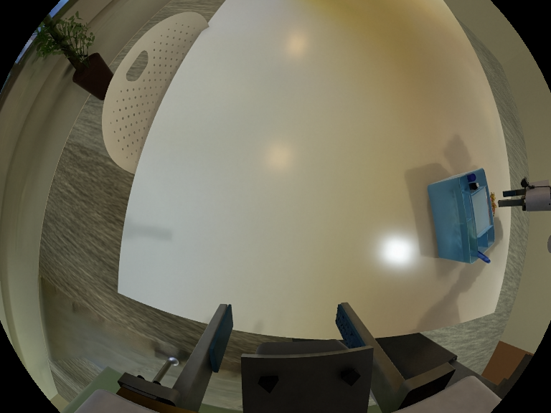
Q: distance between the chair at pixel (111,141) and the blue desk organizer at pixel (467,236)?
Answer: 74.1 centimetres
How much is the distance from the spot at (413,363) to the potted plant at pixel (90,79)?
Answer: 208.0 centimetres
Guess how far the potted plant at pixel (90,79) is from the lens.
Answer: 79.1 centimetres
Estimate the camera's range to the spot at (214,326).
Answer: 10.8 centimetres
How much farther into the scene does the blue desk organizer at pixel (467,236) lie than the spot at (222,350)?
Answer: 19.5 centimetres
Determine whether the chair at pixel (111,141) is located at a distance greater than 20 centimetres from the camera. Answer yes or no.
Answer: yes
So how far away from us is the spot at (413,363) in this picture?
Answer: 31.3 centimetres
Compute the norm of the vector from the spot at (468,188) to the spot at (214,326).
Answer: 51.4 centimetres
